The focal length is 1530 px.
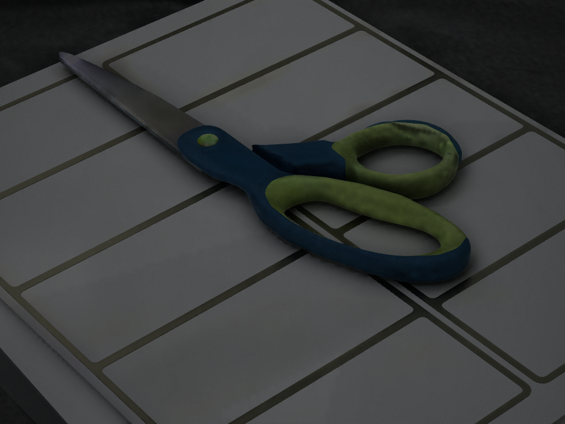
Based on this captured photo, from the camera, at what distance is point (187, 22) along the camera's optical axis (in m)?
0.673

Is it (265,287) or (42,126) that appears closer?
(265,287)

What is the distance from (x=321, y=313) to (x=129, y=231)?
8.3 centimetres

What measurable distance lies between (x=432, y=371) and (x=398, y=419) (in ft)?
0.081

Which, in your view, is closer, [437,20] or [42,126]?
[42,126]

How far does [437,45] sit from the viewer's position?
66.1 cm

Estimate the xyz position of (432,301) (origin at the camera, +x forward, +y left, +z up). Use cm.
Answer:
(52.4, -5.1, -3.1)

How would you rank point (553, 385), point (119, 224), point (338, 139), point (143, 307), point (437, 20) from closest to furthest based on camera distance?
point (553, 385), point (143, 307), point (119, 224), point (338, 139), point (437, 20)

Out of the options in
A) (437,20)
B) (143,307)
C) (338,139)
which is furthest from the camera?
(437,20)

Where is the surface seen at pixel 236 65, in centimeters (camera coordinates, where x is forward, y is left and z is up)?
(64.4, 1.9, 6.2)

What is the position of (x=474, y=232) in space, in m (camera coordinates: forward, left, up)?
(0.553, -0.069, -0.007)

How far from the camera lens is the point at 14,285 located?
538 mm

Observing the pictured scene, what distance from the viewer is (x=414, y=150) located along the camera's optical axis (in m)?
0.593

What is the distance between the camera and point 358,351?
506 millimetres

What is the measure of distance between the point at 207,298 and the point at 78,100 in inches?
5.36

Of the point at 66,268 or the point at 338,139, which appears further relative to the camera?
the point at 338,139

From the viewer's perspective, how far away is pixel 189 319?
0.521 m

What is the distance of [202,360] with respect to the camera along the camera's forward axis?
0.505 meters

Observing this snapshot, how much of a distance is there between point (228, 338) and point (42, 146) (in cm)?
13.6

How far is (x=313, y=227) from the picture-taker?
1.831ft

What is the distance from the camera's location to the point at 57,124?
24.19 inches

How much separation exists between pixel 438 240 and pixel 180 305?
0.310 feet
